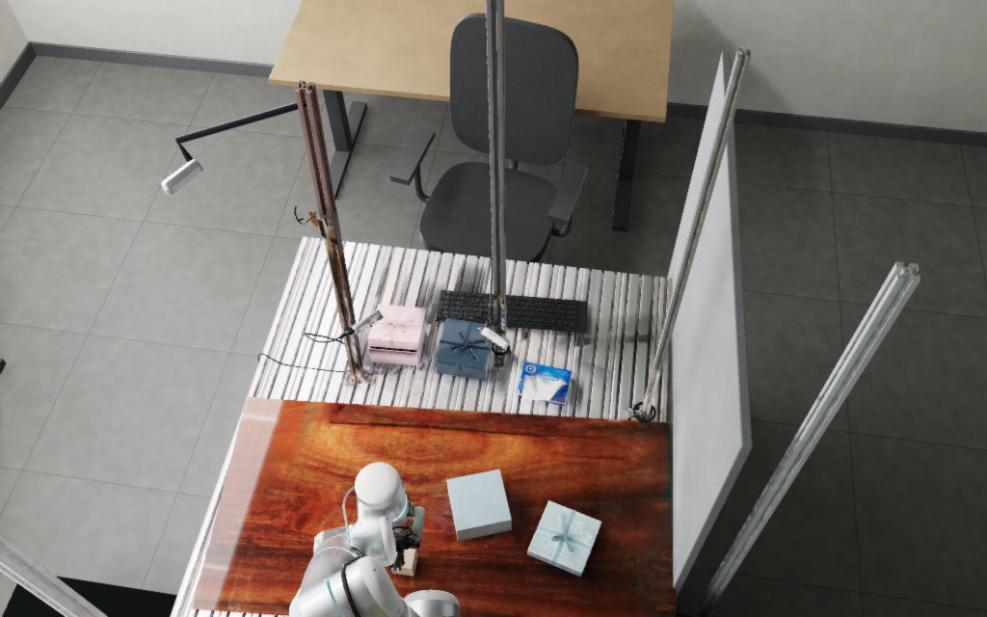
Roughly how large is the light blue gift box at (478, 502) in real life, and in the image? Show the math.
Actual size ~ 16.2 cm
Endpoints: (473, 474), (485, 535)
Apparent size = sqrt((485 - 473)**2 + (535 - 474)**2) = 62 px
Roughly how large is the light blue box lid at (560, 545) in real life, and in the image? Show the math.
Actual size ~ 15.4 cm
Endpoints: (553, 565), (575, 511)
Apparent size = sqrt((575 - 553)**2 + (565 - 511)**2) = 58 px
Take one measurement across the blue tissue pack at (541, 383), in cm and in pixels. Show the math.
Actual size ~ 14.3 cm
Endpoints: (519, 379), (568, 388)
Apparent size = sqrt((568 - 519)**2 + (388 - 379)**2) = 50 px
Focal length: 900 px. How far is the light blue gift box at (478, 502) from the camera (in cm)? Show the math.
Distance = focal length * actual size / apparent size = 900 * 16.2 / 62 = 235.2 cm
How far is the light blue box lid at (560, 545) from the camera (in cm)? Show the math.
Distance = focal length * actual size / apparent size = 900 * 15.4 / 58 = 239.0 cm
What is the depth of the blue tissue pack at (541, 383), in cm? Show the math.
Distance = focal length * actual size / apparent size = 900 * 14.3 / 50 = 257.4 cm
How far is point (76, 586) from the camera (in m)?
2.617
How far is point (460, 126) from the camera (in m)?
3.362
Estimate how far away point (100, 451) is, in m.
3.356
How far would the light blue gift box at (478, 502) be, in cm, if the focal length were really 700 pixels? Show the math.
Distance = focal length * actual size / apparent size = 700 * 16.2 / 62 = 182.9 cm
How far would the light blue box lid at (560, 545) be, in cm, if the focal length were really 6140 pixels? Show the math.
Distance = focal length * actual size / apparent size = 6140 * 15.4 / 58 = 1630.3 cm
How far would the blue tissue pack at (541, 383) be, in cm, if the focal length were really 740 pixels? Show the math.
Distance = focal length * actual size / apparent size = 740 * 14.3 / 50 = 211.6 cm
